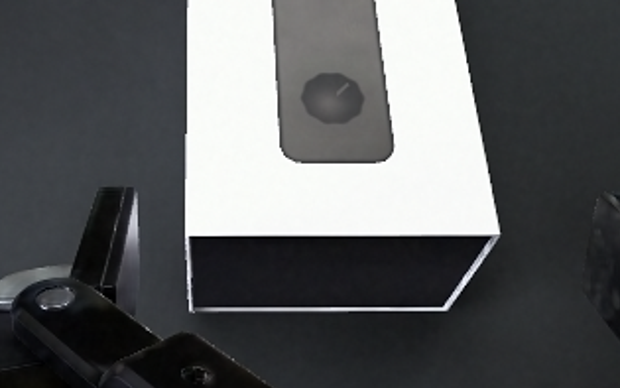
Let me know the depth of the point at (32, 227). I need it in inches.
around 8 inches

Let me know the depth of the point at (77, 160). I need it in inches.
around 9 inches

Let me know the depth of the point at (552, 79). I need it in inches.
around 10 inches

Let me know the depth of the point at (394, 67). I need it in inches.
around 8 inches

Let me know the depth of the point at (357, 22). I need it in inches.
around 8 inches

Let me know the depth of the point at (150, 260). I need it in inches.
around 8 inches

